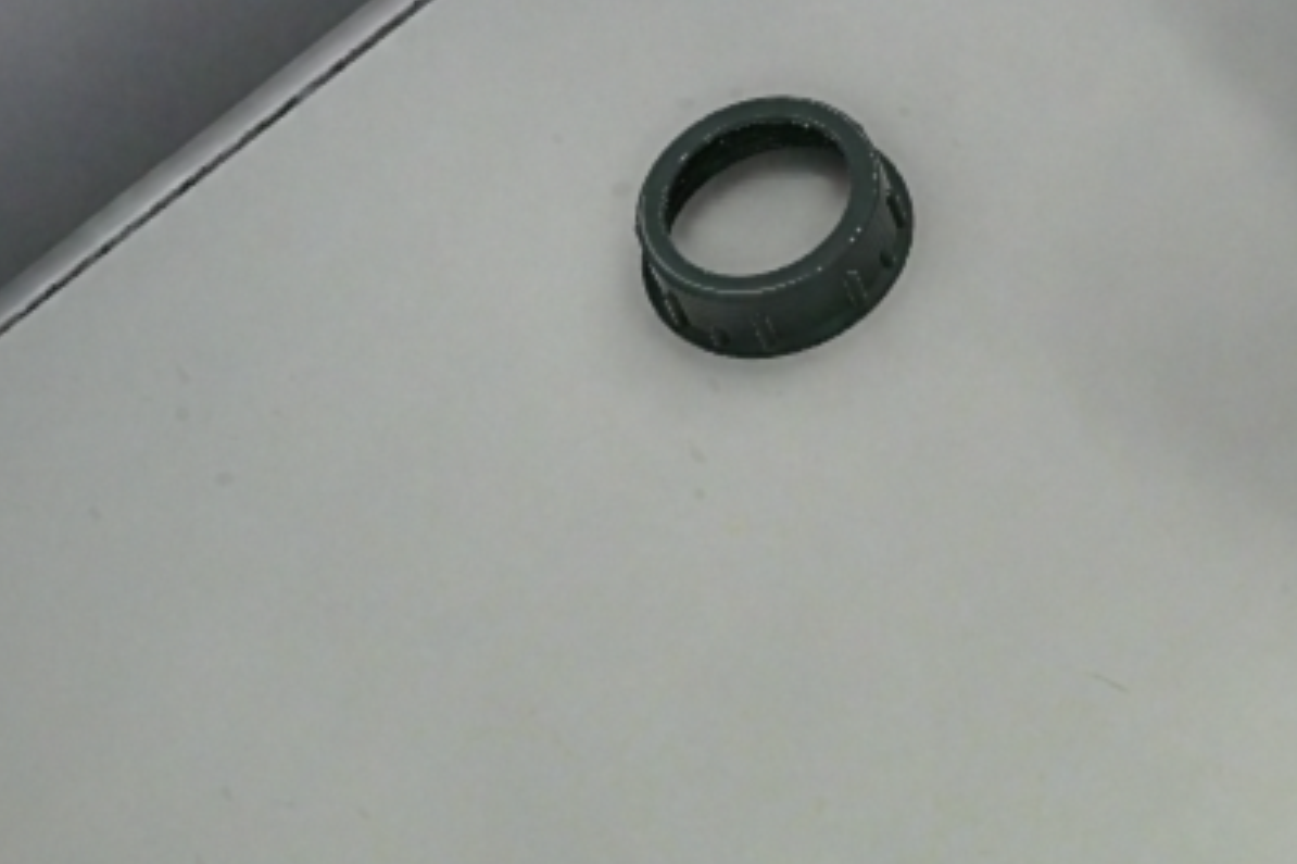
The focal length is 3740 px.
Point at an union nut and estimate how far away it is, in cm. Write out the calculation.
Location: (770, 327)
Opposite edges: (642, 269), (905, 181)
Span in pixels = sqrt((905 - 642)^2 + (269 - 181)^2) = 277 px
Physical span: about 6.9 cm
Distance = focal length * physical span / span in pixels = 3740 * 6.9 / 277 = 93.2 cm
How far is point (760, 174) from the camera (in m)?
0.939
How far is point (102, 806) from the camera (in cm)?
88.0
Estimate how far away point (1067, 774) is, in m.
0.821
